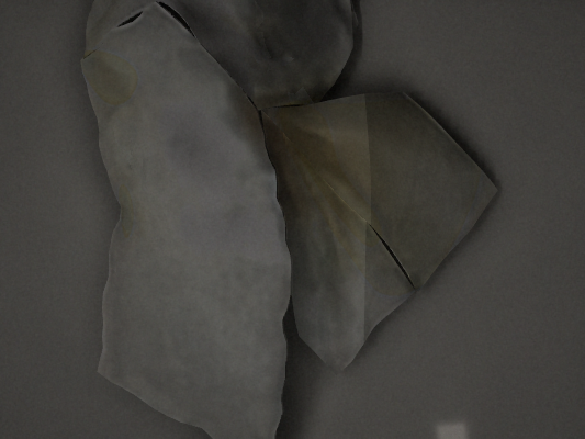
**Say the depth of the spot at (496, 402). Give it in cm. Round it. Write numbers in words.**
thirty-four centimetres

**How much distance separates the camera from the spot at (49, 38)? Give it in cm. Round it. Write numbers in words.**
thirty-four centimetres

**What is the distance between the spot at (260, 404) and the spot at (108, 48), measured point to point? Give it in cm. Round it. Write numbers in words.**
nine centimetres

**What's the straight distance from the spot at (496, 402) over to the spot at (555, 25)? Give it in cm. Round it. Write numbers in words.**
nine centimetres

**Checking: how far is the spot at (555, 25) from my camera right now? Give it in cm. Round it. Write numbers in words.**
thirty-three centimetres

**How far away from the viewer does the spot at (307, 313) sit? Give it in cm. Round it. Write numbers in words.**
thirty-three centimetres

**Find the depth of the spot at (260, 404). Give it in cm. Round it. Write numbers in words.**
thirty-three centimetres

